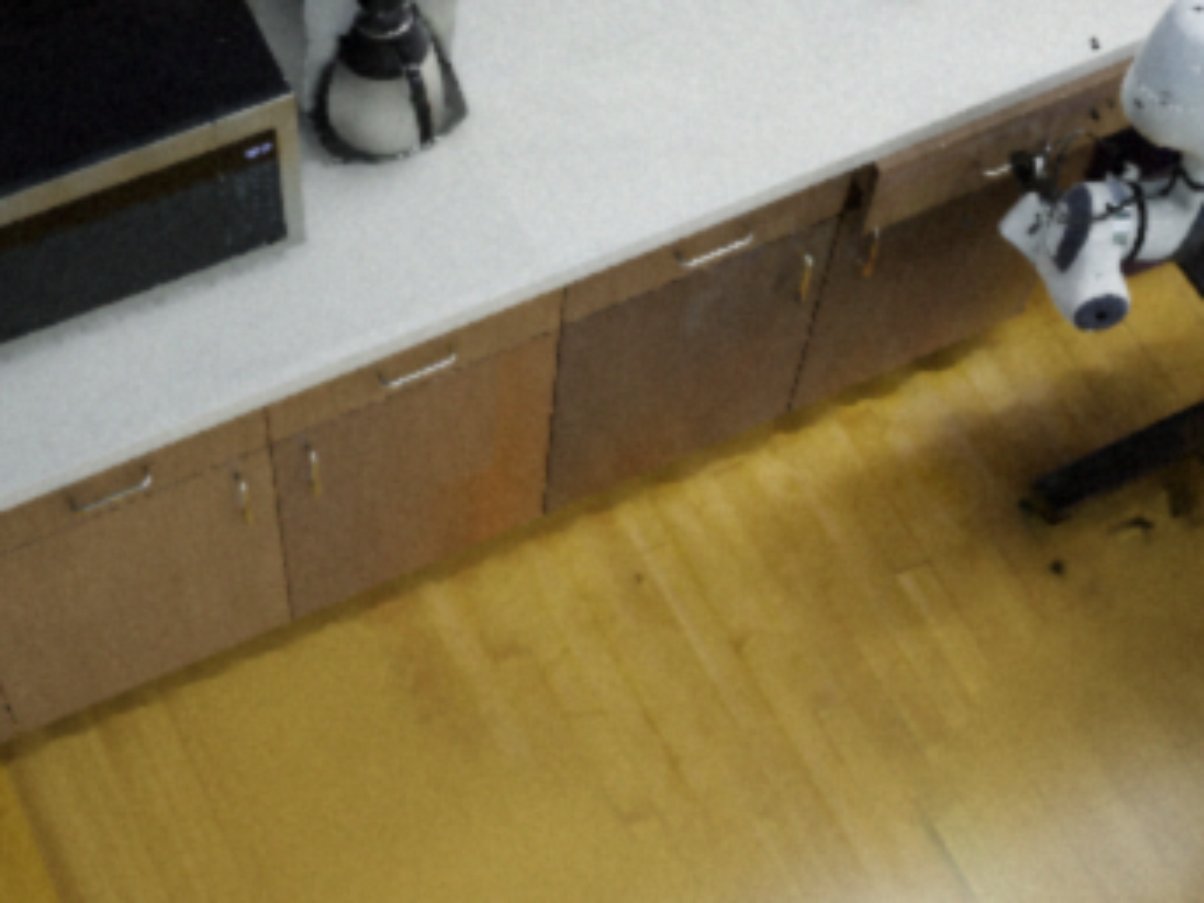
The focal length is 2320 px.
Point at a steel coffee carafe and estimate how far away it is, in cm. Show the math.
Location: (404, 99)
Edge pixels: (332, 77), (441, 77)
Apparent size = 441 − 332 = 109 px
Physical size ≈ 13.8 cm
Depth = focal length × physical size ÷ apparent size = 2320 × 13.8 ÷ 109 = 293.7 cm
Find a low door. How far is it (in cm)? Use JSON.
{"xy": [166, 554], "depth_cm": 317.9}
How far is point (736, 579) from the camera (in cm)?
367.4
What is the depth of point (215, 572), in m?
3.289
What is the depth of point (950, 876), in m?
3.444
